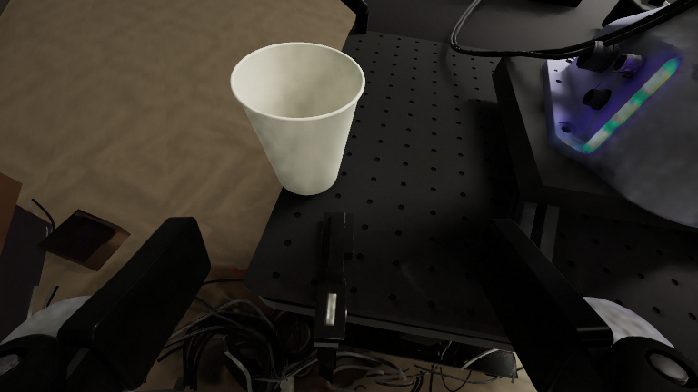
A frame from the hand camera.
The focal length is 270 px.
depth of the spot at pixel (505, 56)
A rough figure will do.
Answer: 33 centimetres
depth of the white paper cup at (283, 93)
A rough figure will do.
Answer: 24 centimetres
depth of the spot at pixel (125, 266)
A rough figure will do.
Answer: 6 centimetres
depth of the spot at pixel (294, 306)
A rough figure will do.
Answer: 21 centimetres
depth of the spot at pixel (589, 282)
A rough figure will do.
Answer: 23 centimetres
